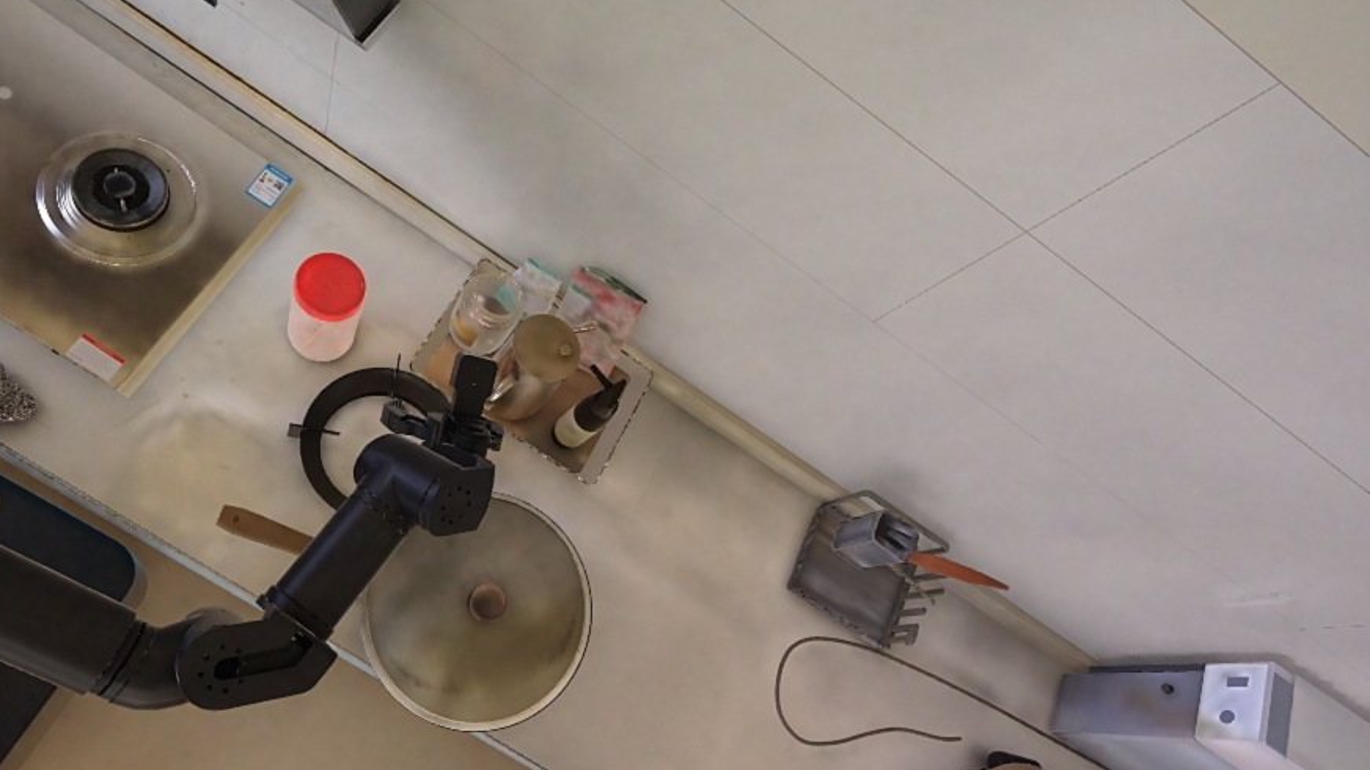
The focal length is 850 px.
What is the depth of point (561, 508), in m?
1.39
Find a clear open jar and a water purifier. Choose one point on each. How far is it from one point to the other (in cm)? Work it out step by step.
Clear open jar: pixel (486, 299), depth ≈ 140.6 cm
Water purifier: pixel (1278, 769), depth ≈ 129.2 cm
Offset across the image ≈ 140.9 cm
Depth offset = 140.6 - 129.2 = 11.4 cm
Straight-line distance = √(offset across the image² + depth offset²) = √(140.9² + 11.4²) = 141.4 cm
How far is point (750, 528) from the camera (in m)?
1.49
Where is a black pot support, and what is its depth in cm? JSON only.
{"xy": [407, 387], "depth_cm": 132.3}
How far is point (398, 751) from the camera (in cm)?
190.9
